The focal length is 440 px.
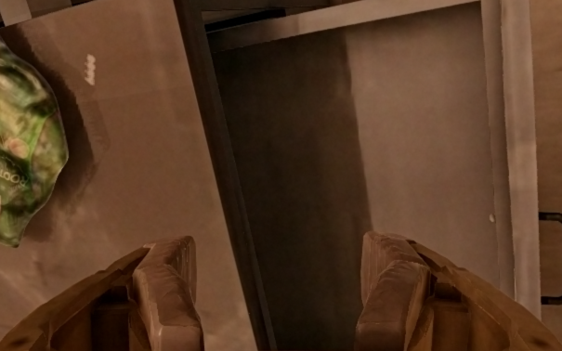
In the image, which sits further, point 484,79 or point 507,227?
point 484,79

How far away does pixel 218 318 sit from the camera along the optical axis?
385mm

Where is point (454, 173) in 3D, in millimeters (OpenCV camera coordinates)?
(197, -3, 497)

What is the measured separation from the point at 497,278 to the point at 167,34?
0.45 metres

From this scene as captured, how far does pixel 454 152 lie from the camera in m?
0.49

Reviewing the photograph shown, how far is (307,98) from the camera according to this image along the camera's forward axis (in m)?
0.54

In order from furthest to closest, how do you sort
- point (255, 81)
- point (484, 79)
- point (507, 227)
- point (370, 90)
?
point (255, 81), point (370, 90), point (484, 79), point (507, 227)

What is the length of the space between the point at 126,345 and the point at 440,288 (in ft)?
0.25

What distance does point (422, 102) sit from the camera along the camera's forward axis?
48.5cm

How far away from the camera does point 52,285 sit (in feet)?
1.54

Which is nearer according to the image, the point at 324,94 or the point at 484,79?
the point at 484,79

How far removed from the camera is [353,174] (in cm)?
54.8

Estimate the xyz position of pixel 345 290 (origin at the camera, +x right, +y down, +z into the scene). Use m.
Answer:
(0.089, 0.158, 0.614)

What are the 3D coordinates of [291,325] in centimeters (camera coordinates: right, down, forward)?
(1.6, 22.7, 67.6)

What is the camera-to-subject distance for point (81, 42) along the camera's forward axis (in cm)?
34.0

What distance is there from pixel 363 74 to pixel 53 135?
0.32 m

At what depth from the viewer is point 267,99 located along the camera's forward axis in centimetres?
56.0

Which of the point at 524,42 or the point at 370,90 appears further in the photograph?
the point at 370,90

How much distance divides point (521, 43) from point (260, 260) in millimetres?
451

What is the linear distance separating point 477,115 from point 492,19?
0.13m

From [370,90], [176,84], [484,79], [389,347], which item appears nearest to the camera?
[389,347]

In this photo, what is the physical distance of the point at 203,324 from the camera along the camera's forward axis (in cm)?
39.5

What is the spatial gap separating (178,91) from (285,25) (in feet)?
0.51
